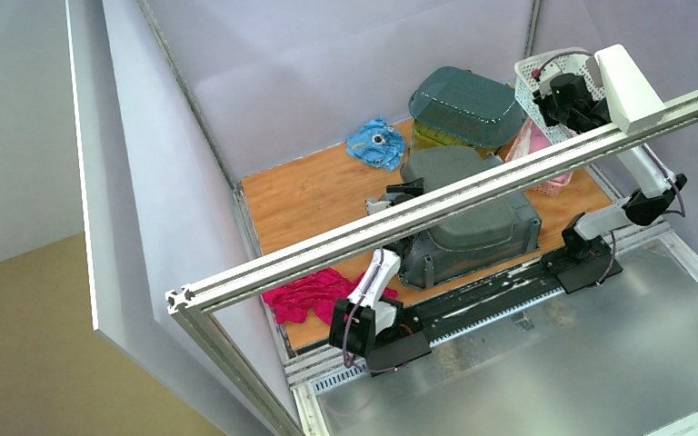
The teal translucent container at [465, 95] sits 5.6 feet from the camera.
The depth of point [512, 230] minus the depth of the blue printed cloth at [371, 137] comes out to -1.6 feet.
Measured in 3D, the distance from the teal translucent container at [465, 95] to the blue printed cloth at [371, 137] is 1.3 feet.
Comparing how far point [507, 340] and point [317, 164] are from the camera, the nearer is point [507, 340].
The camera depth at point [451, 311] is 5.1 feet.
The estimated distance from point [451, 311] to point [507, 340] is 0.6 feet.
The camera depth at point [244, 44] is 5.2 feet.
